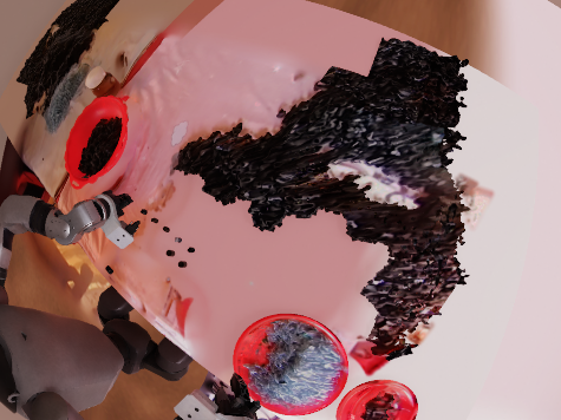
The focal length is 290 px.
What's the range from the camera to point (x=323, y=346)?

About 0.498 m

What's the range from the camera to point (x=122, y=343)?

About 0.580 m

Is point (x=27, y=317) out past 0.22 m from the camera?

Yes

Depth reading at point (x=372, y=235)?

About 0.515 m

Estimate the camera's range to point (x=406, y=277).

About 0.493 m

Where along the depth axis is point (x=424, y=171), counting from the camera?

About 0.537 m

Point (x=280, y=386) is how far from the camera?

About 0.497 m

